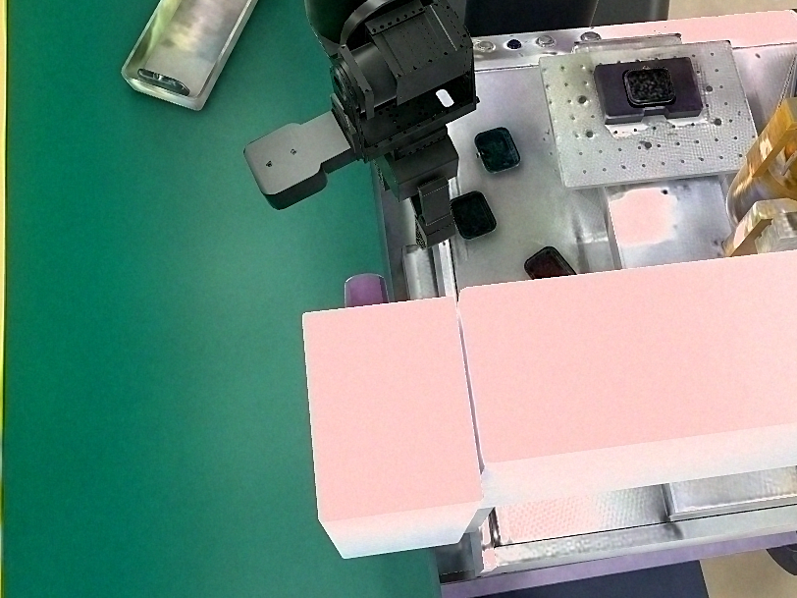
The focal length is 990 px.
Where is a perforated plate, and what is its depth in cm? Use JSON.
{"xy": [582, 116], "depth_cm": 97.7}
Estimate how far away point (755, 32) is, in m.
1.091
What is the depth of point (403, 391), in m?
0.517
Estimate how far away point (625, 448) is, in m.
0.511
